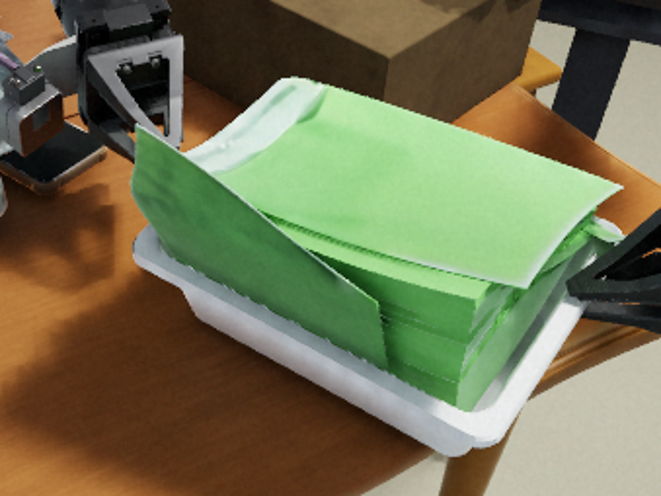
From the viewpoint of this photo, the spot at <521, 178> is 0.59 meters away.
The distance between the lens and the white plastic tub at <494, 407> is 0.53 meters.
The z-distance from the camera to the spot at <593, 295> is 0.57 meters.
